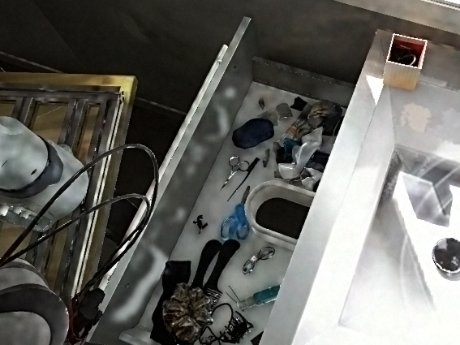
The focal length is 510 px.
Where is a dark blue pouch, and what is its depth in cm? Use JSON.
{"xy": [254, 135], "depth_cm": 120.9}
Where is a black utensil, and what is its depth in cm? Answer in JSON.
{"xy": [225, 256], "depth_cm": 111.2}
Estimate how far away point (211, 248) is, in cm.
112.0
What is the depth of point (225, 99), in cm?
116.5
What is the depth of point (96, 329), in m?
0.90
